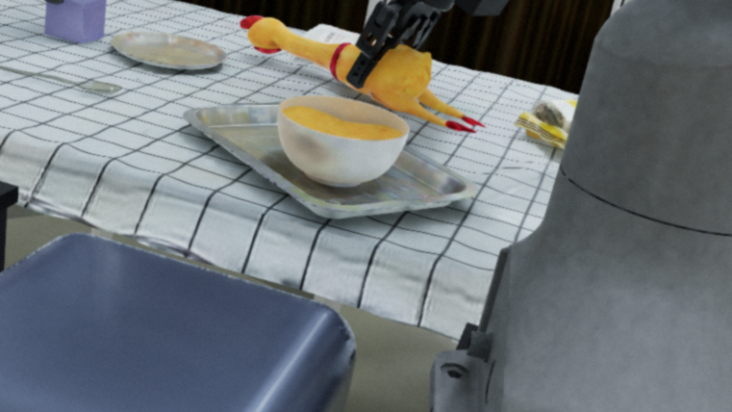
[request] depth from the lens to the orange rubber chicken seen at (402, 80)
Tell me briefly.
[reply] Roughly 107 centimeters from the viewpoint.
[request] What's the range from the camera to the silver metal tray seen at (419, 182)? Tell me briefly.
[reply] Around 86 centimeters.
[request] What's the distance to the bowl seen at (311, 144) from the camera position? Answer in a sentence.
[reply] Its depth is about 77 centimeters.
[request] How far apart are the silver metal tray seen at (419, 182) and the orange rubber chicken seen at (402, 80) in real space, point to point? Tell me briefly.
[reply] Looks like 24 centimeters.
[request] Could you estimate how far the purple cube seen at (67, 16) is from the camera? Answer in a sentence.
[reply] I'd say 109 centimeters.
